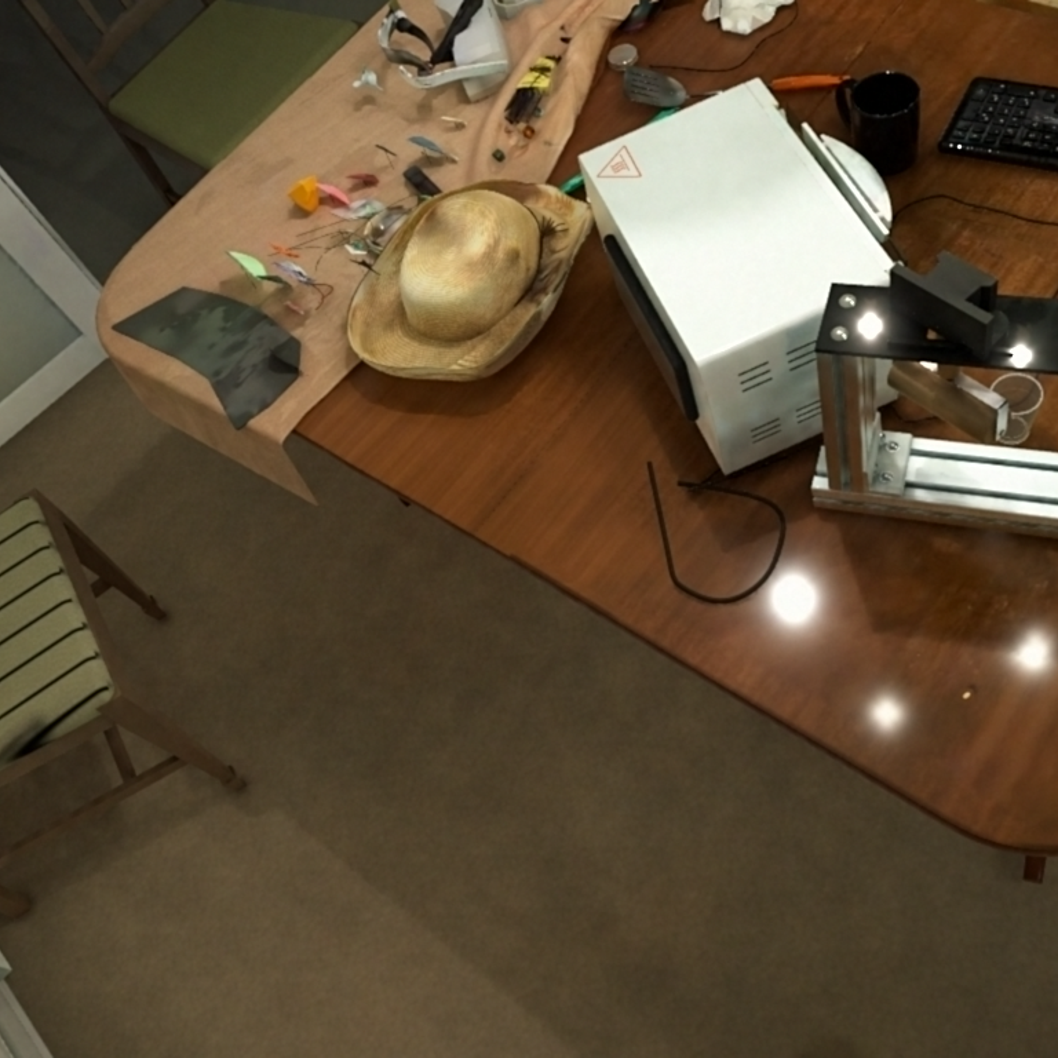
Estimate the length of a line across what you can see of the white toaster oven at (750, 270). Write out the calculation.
Physical size ≈ 28.4 cm
Endpoints: (635, 322), (890, 209)
Size in the image = √((890 − 635)² + (322 − 209)²) = 279 px
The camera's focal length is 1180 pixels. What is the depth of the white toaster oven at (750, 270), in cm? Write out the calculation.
Distance from the camera = focal length × physical size ÷ size in the image = 1180 × 28.4 ÷ 279 = 120.1 cm
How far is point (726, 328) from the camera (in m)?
1.14
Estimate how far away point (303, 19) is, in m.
2.51
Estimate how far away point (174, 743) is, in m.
1.91
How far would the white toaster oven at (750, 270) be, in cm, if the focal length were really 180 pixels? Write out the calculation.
Distance from the camera = focal length × physical size ÷ size in the image = 180 × 28.4 ÷ 279 = 18.3 cm
